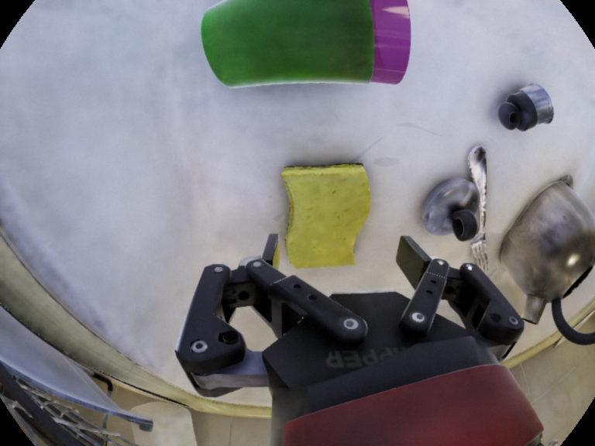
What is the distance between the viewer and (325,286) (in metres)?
0.317

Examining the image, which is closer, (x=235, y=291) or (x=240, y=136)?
(x=235, y=291)

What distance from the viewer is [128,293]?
0.117 meters

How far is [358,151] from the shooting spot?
0.193 m

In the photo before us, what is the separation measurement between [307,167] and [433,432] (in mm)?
192

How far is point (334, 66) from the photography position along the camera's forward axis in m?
0.097

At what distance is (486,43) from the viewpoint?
116 mm

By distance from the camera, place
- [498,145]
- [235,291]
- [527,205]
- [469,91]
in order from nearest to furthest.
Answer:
[235,291], [469,91], [498,145], [527,205]

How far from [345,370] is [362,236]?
0.208m

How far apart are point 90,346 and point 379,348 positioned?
159 mm

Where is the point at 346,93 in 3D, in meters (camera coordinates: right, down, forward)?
(0.038, -0.099, 0.160)

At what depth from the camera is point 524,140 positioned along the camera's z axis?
173 millimetres

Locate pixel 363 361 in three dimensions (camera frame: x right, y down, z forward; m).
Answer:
(0.021, 0.043, 0.064)

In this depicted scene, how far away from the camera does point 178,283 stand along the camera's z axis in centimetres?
18.3

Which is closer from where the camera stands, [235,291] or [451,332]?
[451,332]

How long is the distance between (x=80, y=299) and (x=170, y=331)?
0.328ft

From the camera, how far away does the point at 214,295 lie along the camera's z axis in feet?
0.294
